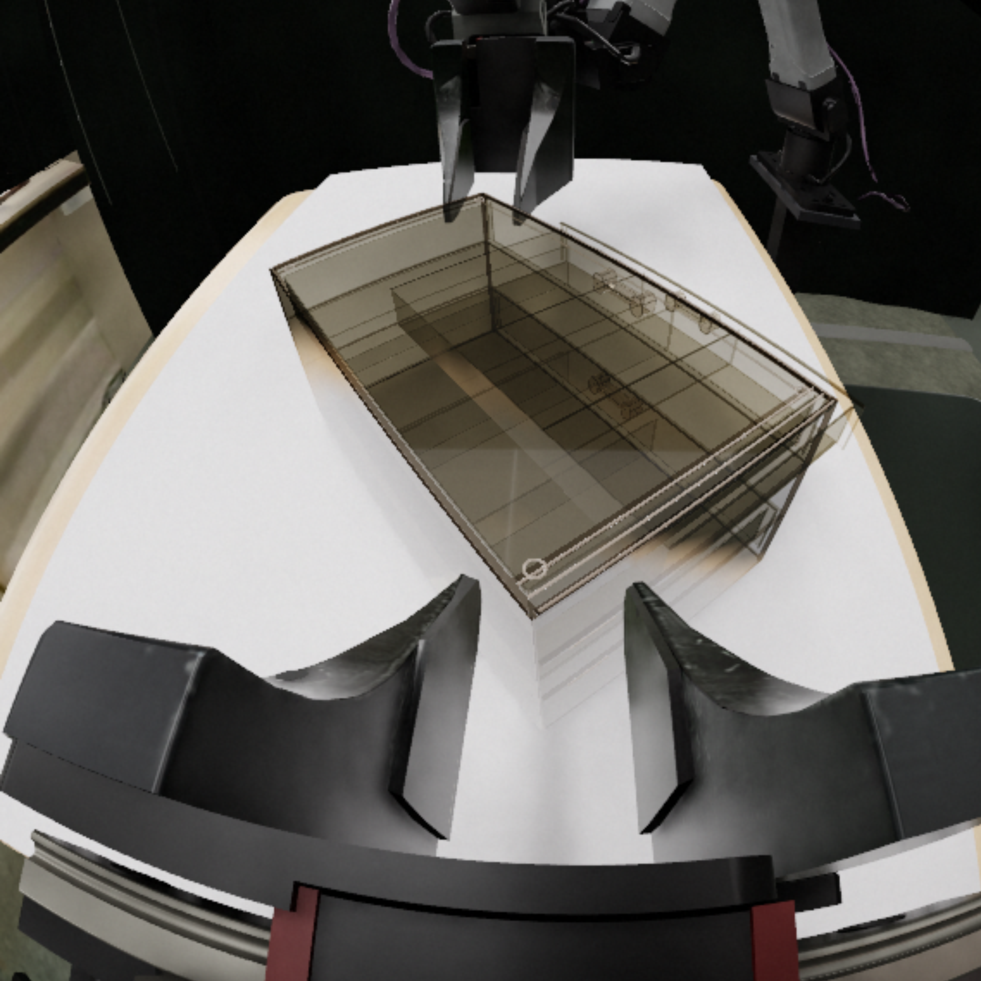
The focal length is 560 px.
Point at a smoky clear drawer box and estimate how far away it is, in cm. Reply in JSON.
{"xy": [681, 452], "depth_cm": 16.3}
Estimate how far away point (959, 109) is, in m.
1.121
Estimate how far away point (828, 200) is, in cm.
52.0
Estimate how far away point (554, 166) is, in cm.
31.0
